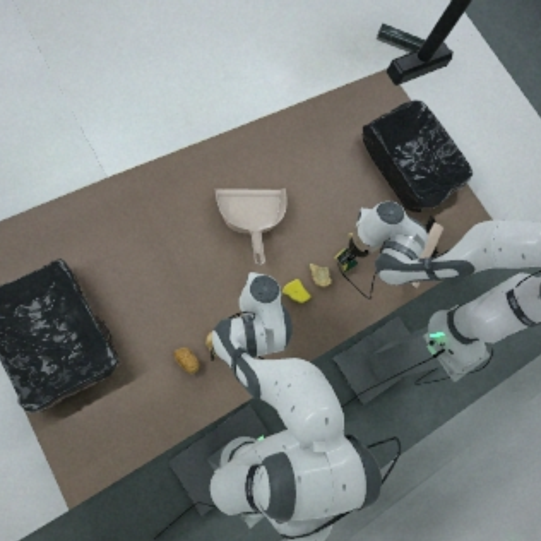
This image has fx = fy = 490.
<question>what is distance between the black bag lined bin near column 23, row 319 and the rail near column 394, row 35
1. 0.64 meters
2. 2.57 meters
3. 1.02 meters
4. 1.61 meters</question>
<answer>4</answer>
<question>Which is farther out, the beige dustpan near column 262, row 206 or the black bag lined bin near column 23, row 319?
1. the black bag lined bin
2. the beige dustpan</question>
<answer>2</answer>
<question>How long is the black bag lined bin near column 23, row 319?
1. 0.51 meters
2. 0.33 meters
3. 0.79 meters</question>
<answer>2</answer>
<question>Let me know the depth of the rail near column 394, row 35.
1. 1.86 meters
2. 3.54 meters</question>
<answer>1</answer>
